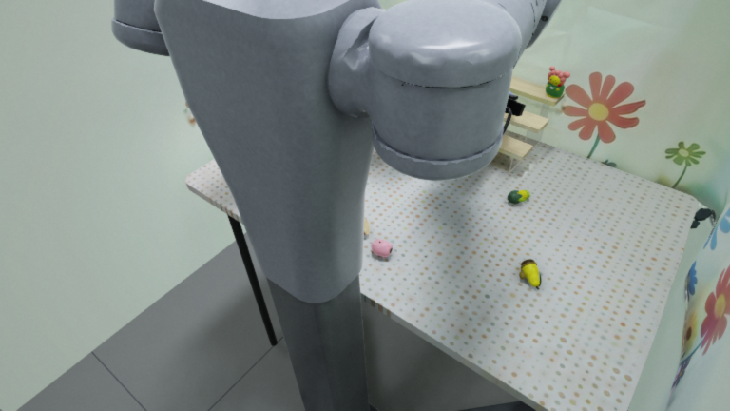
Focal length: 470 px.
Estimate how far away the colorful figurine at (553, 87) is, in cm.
98.9
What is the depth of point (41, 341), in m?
1.04
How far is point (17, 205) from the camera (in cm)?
88.5
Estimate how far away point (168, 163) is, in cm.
111.7
